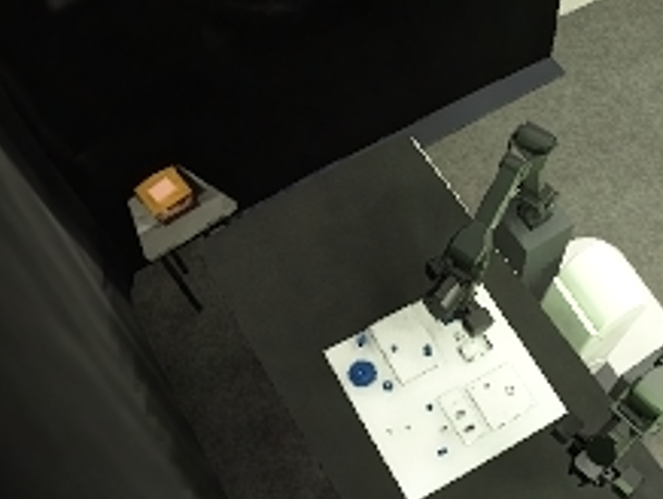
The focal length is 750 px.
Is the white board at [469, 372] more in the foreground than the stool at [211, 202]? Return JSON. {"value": true}
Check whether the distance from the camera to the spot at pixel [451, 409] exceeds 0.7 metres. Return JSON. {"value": true}
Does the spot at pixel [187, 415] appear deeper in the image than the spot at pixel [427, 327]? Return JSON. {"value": true}
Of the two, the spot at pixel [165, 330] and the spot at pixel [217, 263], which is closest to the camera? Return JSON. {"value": "spot at pixel [217, 263]"}
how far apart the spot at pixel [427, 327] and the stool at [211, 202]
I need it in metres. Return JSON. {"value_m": 0.95}
